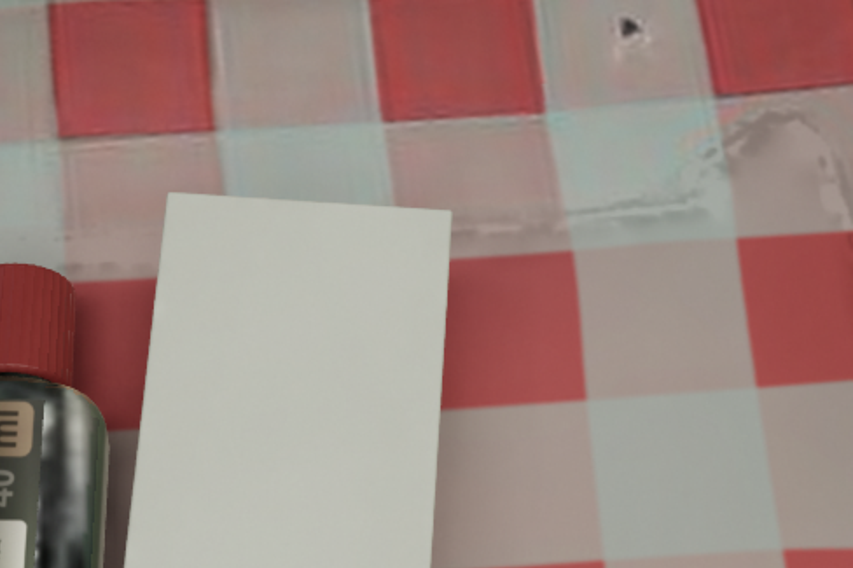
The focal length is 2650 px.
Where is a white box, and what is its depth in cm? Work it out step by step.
Location: (278, 355)
Edge pixels: (132, 482), (435, 502)
Size in the image = √((435 - 132)² + (502 - 482)²) = 304 px
Real size ≈ 6.3 cm
Depth = focal length · real size / size in the image = 2650 · 6.3 / 304 = 54.9 cm
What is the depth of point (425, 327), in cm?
57.0
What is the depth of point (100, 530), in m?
0.59
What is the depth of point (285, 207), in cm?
58.3
